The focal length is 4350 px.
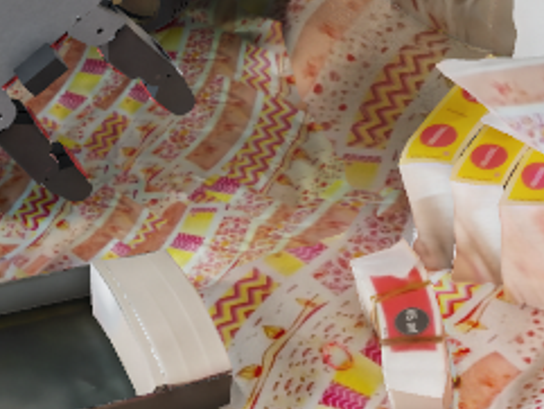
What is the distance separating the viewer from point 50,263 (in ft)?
14.097

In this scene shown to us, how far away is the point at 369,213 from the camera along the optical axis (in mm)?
4324

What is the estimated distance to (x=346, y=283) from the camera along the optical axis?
4253 millimetres

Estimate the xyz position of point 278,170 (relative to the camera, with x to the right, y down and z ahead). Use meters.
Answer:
(0.007, -0.034, 4.376)

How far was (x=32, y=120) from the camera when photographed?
3996 millimetres

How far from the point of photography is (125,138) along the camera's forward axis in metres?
4.424

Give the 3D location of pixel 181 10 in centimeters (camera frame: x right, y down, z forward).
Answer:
(-9.3, -20.0, 448.9)

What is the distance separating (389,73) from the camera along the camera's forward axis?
175.64 inches

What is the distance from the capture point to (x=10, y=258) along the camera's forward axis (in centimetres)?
430.1

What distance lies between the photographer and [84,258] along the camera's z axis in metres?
4.302

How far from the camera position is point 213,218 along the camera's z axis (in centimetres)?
433.4
